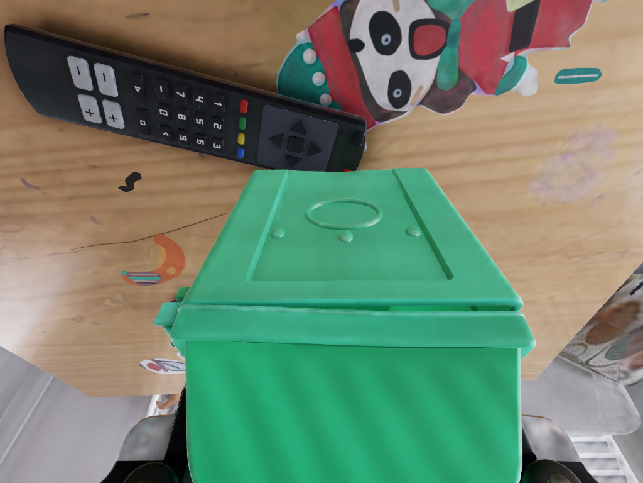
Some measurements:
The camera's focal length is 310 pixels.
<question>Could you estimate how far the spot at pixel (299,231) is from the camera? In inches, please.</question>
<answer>3.5</answer>
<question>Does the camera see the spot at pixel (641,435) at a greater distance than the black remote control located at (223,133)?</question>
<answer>yes</answer>
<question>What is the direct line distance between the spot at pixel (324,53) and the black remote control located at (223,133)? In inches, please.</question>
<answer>2.3</answer>
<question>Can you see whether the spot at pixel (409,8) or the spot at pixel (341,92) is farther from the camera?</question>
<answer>spot at pixel (341,92)</answer>
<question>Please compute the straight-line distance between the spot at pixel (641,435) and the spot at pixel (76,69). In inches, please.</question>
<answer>79.8</answer>
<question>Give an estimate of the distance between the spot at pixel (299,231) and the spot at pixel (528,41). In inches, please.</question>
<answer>5.3</answer>
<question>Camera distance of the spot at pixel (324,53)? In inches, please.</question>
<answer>5.4</answer>
